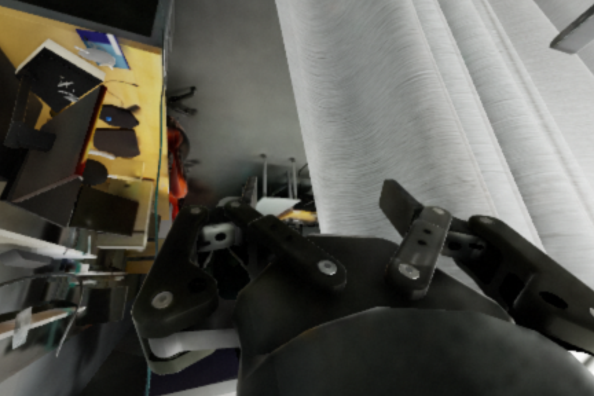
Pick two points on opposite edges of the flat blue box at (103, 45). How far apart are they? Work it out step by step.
Real span ≈ 13.4 cm
Endpoints: (100, 65), (105, 33)
Apparent span = sqrt((105 - 100)^2 + (65 - 33)^2) = 32 px
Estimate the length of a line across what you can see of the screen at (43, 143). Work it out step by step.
Real span ≈ 57.7 cm
Endpoints: (28, 197), (66, 66)
Apparent span = sqrt((66 - 28)^2 + (197 - 66)^2) = 136 px
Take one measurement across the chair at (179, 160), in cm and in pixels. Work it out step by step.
Real span ≈ 65.5 cm
Endpoints: (177, 121), (182, 196)
Apparent span = sqrt((182 - 177)^2 + (196 - 121)^2) = 75 px
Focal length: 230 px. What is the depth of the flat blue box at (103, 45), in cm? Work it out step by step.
Depth = focal length * real span / apparent span = 230 * 13.4 / 32 = 96.3 cm
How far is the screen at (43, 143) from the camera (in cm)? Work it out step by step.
Depth = focal length * real span / apparent span = 230 * 57.7 / 136 = 97.6 cm
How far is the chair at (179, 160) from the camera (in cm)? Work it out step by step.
Depth = focal length * real span / apparent span = 230 * 65.5 / 75 = 200.9 cm
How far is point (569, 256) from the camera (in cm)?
22.5
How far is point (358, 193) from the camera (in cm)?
28.1
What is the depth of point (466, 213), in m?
0.185
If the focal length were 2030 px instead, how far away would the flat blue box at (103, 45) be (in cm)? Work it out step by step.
Depth = focal length * real span / apparent span = 2030 * 13.4 / 32 = 850.1 cm
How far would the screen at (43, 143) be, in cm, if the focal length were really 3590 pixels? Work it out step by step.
Depth = focal length * real span / apparent span = 3590 * 57.7 / 136 = 1523.1 cm
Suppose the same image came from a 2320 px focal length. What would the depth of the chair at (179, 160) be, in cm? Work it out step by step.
Depth = focal length * real span / apparent span = 2320 * 65.5 / 75 = 2026.1 cm
